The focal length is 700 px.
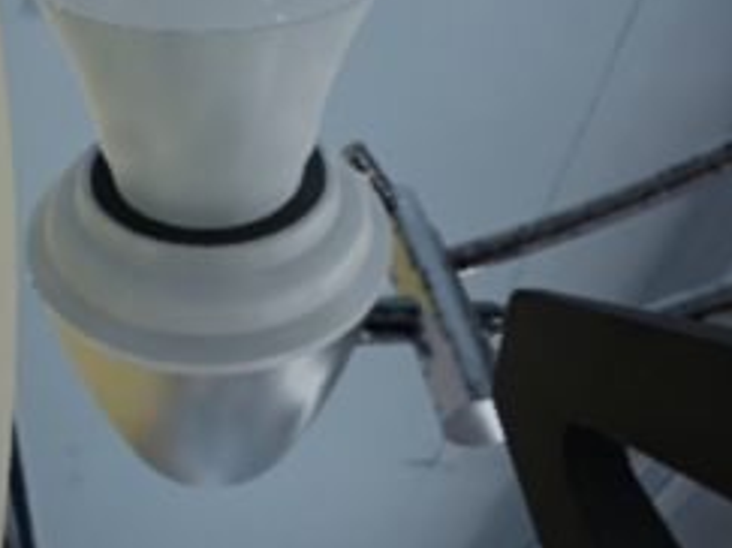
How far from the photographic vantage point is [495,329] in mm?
134

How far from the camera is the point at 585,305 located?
66 millimetres

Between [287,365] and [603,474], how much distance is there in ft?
0.133

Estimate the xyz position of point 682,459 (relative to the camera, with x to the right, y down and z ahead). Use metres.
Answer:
(0.020, 0.012, 0.055)

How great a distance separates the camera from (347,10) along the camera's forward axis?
72mm

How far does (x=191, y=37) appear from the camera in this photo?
0.211 feet

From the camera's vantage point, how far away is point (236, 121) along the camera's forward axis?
7.7cm

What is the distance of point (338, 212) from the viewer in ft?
0.338

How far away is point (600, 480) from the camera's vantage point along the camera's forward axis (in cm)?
6.9

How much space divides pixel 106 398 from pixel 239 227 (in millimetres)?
36

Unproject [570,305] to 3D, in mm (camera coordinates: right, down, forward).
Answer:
(17, 2, 67)

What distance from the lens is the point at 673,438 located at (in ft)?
0.182

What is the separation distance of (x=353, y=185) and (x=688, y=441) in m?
0.065

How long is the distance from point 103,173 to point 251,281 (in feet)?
0.096

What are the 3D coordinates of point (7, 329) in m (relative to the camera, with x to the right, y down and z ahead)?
(-0.195, 0.031, 0.351)

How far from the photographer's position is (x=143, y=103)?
2.91 inches

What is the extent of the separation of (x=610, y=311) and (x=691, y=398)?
0.011 meters
